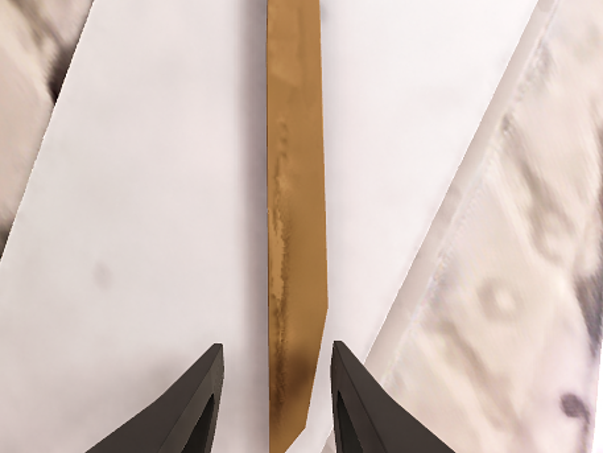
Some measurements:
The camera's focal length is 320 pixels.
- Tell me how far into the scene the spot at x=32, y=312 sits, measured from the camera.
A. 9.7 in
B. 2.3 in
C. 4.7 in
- C. 4.7 in
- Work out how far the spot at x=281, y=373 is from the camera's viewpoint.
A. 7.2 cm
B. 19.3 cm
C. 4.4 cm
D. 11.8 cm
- D. 11.8 cm
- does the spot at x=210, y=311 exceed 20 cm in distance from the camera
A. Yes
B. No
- B. No
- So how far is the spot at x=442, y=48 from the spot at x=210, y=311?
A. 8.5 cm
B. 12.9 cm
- B. 12.9 cm
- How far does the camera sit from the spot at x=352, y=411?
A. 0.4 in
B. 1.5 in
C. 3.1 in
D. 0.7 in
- C. 3.1 in
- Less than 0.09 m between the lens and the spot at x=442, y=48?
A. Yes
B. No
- B. No
